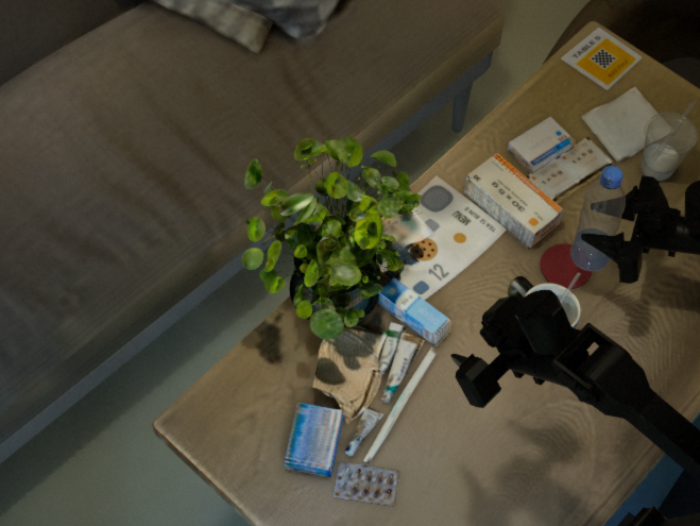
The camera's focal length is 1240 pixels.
### How far off is the green potted plant near (348, 258) from whoever took this picture?
A: 49 cm
B: 77 cm
C: 121 cm
D: 190 cm
D

### does the white box near (539, 152) sit further than 400 cm away from the lens
A: No
B: Yes
A

### Find the distance between the clear water bottle near (600, 214) and the camera.
A: 112 cm
B: 193 cm
B

### camera to the long white strip near (416, 375) distance pls
A: 203 cm
B: 103 cm
C: 52 cm
A

### What is the Euclidean distance between the white box near (539, 152) and the green potted plant near (348, 258)?
A: 386 cm
B: 102 cm
C: 52 cm
D: 198 cm
C

